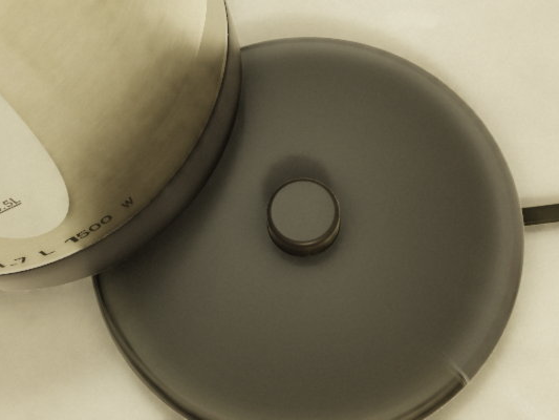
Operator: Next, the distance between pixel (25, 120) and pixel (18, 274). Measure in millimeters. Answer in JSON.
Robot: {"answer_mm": 79}
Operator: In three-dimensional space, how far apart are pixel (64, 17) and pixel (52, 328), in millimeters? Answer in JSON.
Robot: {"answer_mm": 144}
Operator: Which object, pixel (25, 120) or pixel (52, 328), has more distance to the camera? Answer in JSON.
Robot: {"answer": "pixel (52, 328)"}
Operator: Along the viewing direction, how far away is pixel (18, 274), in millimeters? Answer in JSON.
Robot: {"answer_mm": 258}
